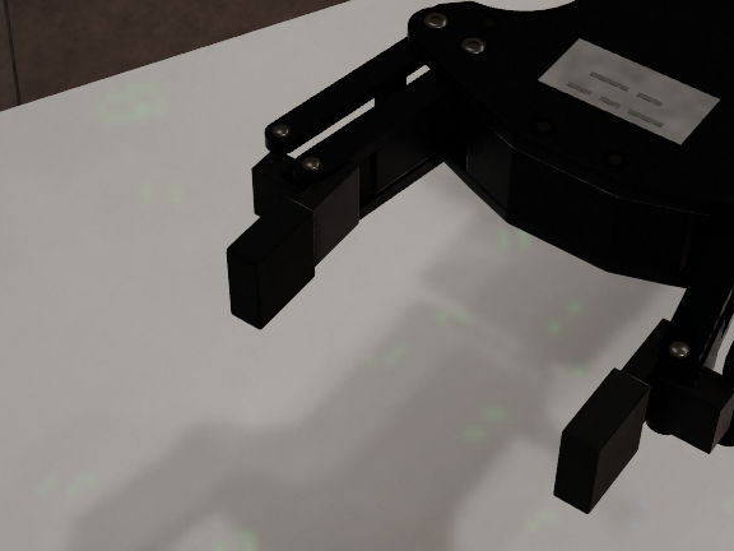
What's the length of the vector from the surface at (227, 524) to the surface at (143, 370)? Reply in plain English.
Straight-line distance, the surface at (227, 524) to the surface at (143, 370): 6.5 cm.
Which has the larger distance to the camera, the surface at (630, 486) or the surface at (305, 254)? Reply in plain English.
From the camera's viewpoint, the farther of the surface at (630, 486) and the surface at (305, 254) is the surface at (630, 486).
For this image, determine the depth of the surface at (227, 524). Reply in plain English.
The image puts the surface at (227, 524) at a depth of 50.3 cm.
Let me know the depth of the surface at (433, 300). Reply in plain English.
In camera coordinates, the surface at (433, 300) has a depth of 56.8 cm.
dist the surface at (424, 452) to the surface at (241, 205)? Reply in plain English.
The estimated distance from the surface at (241, 205) to the surface at (424, 452) is 12.0 cm.
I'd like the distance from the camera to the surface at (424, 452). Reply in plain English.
From the lens, the surface at (424, 452) is about 52.4 cm away.
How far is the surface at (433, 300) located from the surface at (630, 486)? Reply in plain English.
As the crow flies, the surface at (433, 300) to the surface at (630, 486) is 9.2 cm.
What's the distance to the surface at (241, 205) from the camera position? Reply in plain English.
The camera is separated from the surface at (241, 205) by 59.5 cm.
